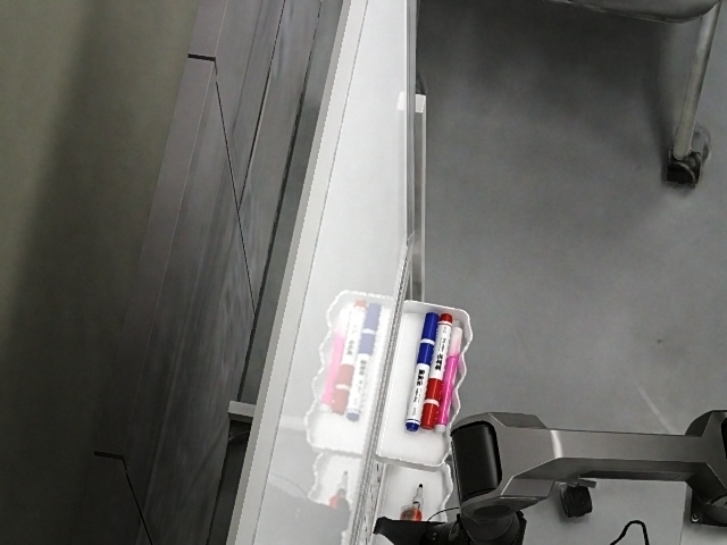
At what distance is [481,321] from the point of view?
336.1 cm

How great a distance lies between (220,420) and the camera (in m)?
3.152

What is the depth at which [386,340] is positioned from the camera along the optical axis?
245.7 centimetres

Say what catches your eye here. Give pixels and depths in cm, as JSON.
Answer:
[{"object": "grey chair", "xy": [675, 10], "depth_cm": 308.0}, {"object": "blue marker", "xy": [417, 407], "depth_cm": 260.0}, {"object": "pink highlighter", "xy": [448, 370], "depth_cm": 262.2}]

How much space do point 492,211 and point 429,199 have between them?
0.098 m

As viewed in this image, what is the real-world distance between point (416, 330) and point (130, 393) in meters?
0.376

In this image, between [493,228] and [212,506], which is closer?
[212,506]

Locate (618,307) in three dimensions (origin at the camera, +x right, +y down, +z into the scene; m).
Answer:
(0.381, 0.052, 3.366)

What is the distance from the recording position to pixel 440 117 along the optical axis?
11.491 ft

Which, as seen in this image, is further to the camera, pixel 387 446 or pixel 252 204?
pixel 252 204

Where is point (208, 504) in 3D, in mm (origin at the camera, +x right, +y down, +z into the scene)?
(-217, 326, 3155)

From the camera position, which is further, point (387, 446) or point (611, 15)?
point (611, 15)

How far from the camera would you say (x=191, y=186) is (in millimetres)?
2603

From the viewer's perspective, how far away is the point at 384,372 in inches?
97.52

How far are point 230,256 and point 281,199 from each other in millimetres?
436

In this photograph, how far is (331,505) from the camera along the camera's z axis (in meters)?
2.096

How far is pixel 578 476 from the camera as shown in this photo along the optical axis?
2.294m

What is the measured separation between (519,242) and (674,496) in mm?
457
